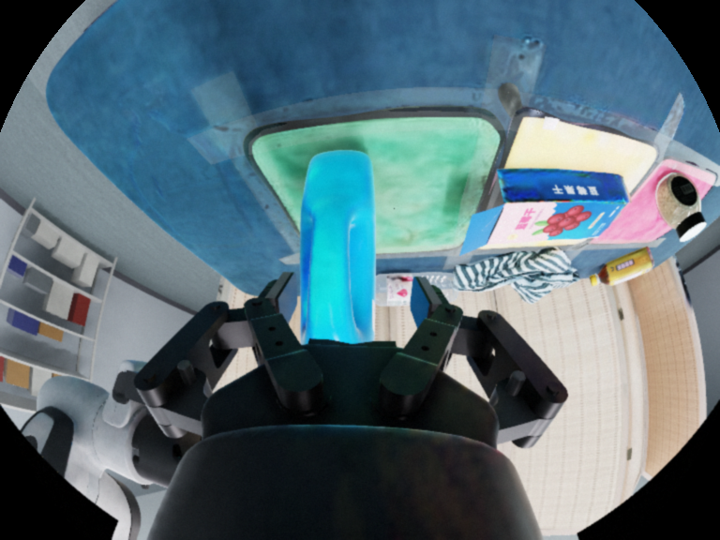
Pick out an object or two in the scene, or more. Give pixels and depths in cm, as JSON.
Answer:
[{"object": "blue pump bottle", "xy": [352, 321], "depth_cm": 18.1}]

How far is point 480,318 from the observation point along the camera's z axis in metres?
0.105

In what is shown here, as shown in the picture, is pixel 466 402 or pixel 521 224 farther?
pixel 521 224

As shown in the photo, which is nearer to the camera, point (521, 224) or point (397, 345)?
point (521, 224)

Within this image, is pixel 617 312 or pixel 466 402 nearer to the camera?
pixel 466 402

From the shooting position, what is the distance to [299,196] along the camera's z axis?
1.098ft

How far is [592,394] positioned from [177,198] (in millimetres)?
1235

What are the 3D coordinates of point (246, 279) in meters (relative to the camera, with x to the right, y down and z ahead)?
(-0.279, 0.024, 0.610)

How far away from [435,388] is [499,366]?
0.035 metres

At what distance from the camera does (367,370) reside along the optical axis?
0.076m

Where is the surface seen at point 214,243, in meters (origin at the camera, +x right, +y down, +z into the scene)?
(-0.274, -0.050, 0.446)

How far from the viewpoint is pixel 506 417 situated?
6.3 centimetres

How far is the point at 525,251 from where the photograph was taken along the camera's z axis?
46.9 centimetres

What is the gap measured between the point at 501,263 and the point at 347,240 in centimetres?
43.5

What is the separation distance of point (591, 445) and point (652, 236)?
0.713 metres

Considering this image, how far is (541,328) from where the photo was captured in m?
0.831

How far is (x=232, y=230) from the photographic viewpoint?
409 millimetres

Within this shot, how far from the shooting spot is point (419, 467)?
2.4cm
